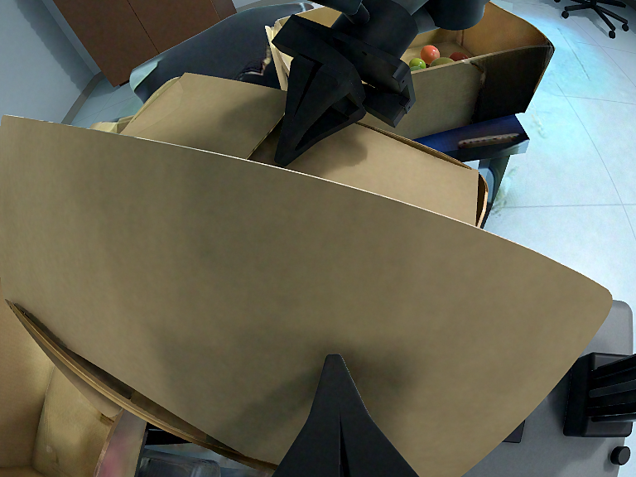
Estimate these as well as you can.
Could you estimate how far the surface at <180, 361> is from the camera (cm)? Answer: 12.9 cm.
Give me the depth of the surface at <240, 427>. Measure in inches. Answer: 5.3 in.
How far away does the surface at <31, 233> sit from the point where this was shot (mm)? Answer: 137 mm.
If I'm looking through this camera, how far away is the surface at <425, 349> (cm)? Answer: 10.0 cm.
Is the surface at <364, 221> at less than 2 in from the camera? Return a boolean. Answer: False
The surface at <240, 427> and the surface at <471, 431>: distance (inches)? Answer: 4.1 in.
